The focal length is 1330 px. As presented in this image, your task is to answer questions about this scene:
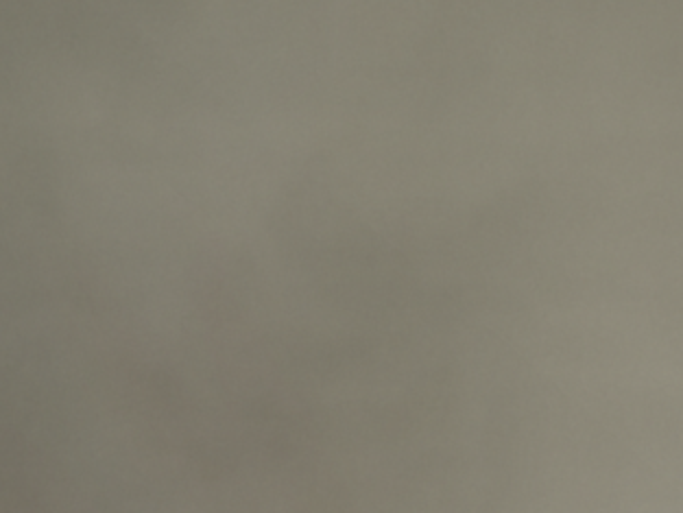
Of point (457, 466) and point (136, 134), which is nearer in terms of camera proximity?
point (136, 134)

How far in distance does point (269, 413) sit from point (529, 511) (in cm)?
3.3

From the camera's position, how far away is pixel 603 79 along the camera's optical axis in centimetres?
12.5

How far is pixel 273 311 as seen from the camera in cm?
14.0

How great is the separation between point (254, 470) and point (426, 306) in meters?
0.030

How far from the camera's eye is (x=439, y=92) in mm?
126

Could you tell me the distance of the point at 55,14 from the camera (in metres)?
0.122

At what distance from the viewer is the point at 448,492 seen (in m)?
0.154

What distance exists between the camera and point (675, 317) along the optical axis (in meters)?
0.140

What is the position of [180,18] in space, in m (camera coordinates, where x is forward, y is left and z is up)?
(0.122, 0.015, 0.022)

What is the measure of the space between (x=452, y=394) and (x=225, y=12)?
0.050 metres

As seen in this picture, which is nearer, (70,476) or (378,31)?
(378,31)

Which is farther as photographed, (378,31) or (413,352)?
(413,352)

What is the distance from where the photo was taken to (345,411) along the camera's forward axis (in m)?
0.148

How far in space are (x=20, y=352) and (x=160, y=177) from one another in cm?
2.7

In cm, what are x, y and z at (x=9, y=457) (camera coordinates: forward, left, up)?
(15.2, 3.7, -2.3)

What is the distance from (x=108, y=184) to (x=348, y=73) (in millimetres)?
27

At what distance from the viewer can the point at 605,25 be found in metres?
0.122

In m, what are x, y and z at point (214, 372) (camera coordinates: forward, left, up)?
(0.145, 0.014, -0.013)

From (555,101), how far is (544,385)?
0.114ft

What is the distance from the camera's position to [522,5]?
121mm
